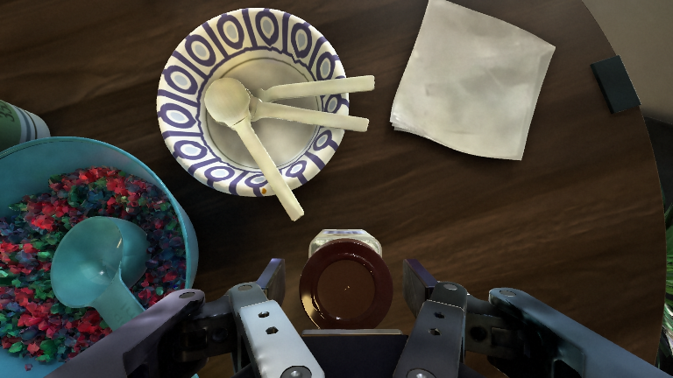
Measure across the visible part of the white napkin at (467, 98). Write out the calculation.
True size ≈ 12.2 cm
Edge pixels: (451, 148), (494, 17)
Size in the image = sqrt((494 - 451)^2 + (148 - 17)^2) = 138 px
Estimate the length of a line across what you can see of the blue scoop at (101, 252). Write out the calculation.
True size ≈ 6.3 cm
Edge pixels: (95, 308), (106, 217)
Size in the image = sqrt((106 - 95)^2 + (308 - 217)^2) = 92 px
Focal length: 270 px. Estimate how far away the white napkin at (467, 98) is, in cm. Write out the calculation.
Depth = focal length * true size / size in the image = 270 * 12.2 / 138 = 23.9 cm
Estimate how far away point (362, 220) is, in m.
0.233
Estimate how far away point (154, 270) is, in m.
0.198
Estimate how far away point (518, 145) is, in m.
0.228
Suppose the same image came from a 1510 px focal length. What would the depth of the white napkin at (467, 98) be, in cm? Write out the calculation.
Depth = focal length * true size / size in the image = 1510 * 12.2 / 138 = 133.5 cm
